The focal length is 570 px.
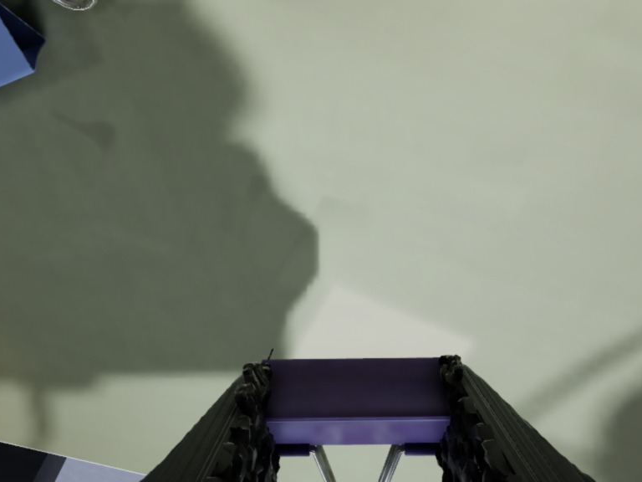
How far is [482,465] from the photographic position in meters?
0.071

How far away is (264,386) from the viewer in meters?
0.089

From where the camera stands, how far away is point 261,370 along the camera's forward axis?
9.1cm

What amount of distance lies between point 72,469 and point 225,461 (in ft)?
4.779

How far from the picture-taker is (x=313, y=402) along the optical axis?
0.091 meters

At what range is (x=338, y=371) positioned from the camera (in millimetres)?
96

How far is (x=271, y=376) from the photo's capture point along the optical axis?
0.095 meters

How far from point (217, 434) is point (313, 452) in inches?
1.28

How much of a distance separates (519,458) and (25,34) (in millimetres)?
126

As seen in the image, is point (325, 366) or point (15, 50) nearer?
point (325, 366)

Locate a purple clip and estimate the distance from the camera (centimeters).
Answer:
(336,399), 9.1 centimeters

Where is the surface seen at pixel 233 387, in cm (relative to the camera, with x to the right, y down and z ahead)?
(-1.3, 2.2, 8.8)

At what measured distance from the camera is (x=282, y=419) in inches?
3.49

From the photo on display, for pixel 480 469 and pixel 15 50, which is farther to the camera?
pixel 15 50

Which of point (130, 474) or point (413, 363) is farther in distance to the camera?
point (130, 474)

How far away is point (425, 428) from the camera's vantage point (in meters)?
0.092

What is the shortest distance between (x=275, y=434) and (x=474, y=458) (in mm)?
36

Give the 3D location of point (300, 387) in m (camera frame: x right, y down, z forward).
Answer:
(-0.003, 0.024, 0.094)
